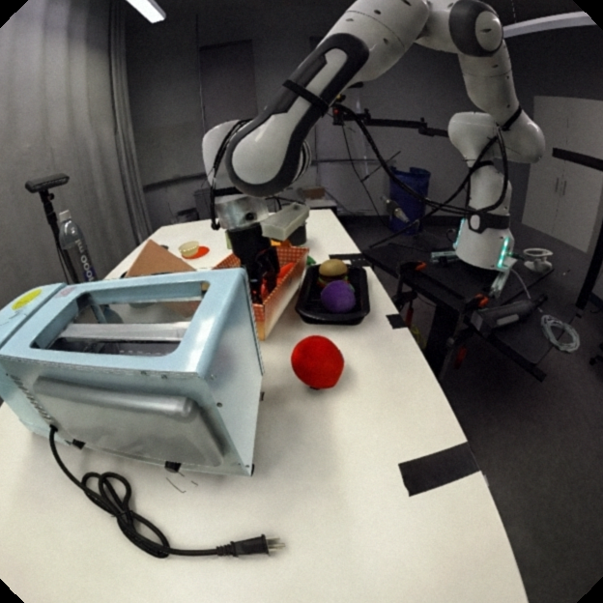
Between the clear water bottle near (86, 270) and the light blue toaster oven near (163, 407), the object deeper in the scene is the clear water bottle.
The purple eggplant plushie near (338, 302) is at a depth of 54.6 centimetres.
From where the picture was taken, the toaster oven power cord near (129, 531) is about 20.3 centimetres away.
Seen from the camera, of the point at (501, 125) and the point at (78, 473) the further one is the point at (501, 125).
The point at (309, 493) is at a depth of 28.2 centimetres.
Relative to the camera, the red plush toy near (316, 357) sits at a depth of 38.6 centimetres.
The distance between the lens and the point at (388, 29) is 23.7 centimetres.
